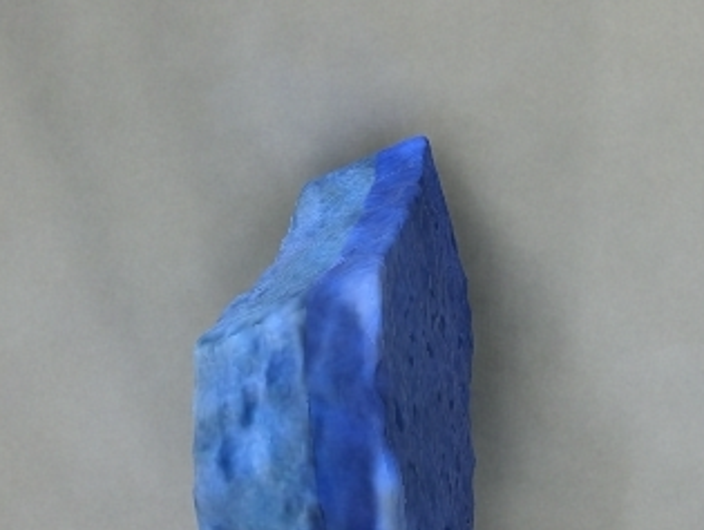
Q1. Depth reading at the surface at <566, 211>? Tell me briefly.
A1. Maybe 157 millimetres.

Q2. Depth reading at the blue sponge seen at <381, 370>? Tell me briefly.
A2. Maybe 88 millimetres.

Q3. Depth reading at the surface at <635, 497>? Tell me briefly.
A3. Maybe 181 millimetres.

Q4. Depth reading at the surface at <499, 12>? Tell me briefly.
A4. Maybe 143 millimetres.

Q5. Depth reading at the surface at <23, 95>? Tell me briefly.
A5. Maybe 139 millimetres.

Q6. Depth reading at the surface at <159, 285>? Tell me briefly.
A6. Maybe 152 millimetres.

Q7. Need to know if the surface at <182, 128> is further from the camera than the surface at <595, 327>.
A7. No.

